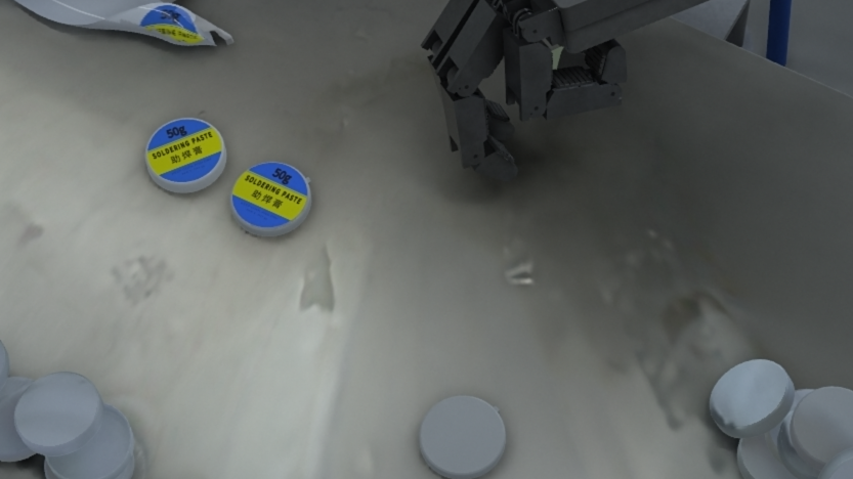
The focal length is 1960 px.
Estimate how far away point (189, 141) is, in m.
1.277
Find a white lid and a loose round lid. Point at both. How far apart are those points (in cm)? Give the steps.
White lid: pixel (461, 423), depth ≈ 117.8 cm
Loose round lid: pixel (62, 414), depth ≈ 115.5 cm
Difference across the image ≈ 23.4 cm
Depth difference = 117.8 - 115.5 = 2.3 cm
Straight-line distance = √(difference across the image² + depth difference²) = √(23.4² + 2.3²) = 23.5 cm
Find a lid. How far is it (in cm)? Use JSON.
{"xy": [834, 412], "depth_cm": 114.5}
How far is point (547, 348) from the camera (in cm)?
121.2
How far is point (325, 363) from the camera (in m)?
1.206
